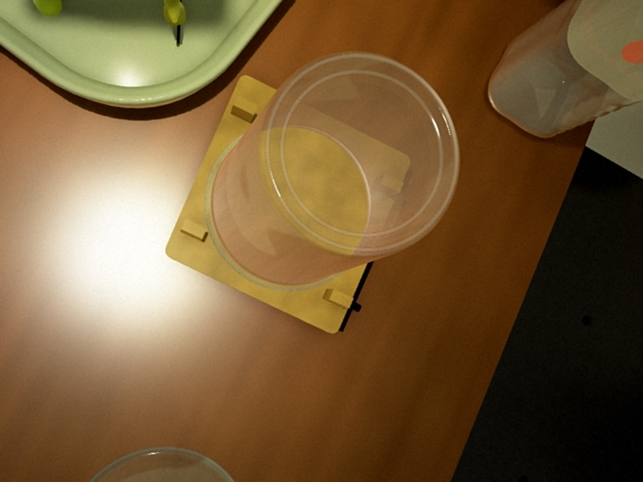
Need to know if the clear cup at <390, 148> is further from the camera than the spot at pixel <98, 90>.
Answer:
No
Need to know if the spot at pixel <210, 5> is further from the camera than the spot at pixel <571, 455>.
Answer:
No
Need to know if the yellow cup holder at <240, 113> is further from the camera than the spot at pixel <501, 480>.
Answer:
No
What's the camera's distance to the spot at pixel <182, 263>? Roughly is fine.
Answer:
Roughly 0.35 m
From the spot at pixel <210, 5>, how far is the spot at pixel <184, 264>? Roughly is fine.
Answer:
Roughly 0.14 m
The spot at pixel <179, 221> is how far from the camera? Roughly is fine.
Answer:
Roughly 0.35 m
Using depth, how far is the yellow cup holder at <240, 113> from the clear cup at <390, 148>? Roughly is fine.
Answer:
Roughly 0.15 m
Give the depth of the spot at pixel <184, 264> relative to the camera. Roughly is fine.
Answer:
Roughly 0.35 m
